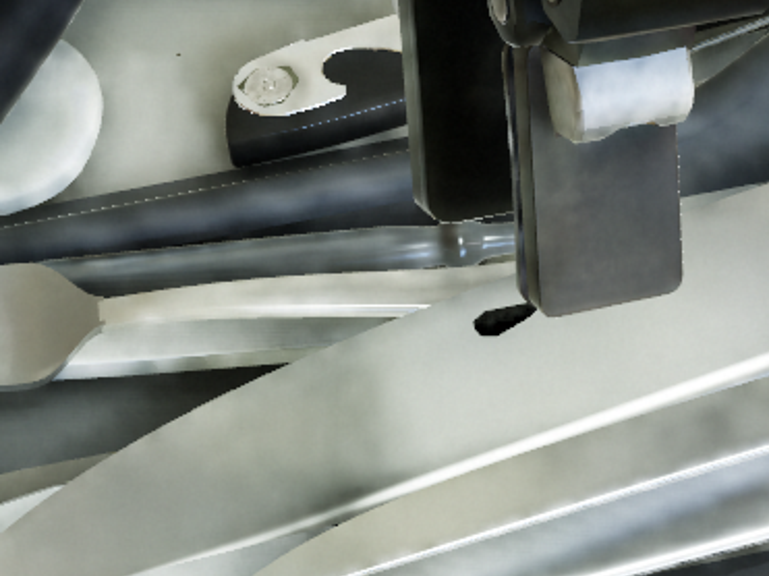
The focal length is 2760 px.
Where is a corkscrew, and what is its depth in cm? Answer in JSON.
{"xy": [324, 104], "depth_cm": 54.1}
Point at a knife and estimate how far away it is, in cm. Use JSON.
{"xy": [394, 533], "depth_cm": 46.7}
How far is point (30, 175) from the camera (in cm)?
53.6
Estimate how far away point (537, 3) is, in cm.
34.3
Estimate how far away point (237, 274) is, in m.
0.517
